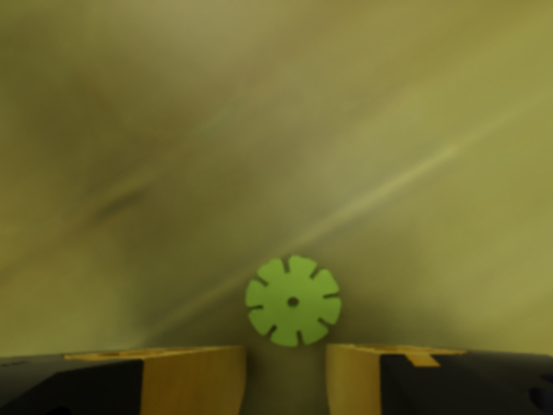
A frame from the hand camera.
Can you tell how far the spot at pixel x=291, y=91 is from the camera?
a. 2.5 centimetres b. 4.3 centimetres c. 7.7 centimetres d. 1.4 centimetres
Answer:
c.
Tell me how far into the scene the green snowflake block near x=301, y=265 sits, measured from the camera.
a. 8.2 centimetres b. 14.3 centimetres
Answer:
a.
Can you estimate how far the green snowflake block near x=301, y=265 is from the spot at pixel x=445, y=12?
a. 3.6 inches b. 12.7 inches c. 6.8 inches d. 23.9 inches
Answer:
a.
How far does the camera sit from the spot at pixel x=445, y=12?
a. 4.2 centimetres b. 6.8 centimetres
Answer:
b.
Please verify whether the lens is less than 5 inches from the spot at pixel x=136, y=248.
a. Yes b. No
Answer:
a.
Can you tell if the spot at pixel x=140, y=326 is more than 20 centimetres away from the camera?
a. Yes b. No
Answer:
b.
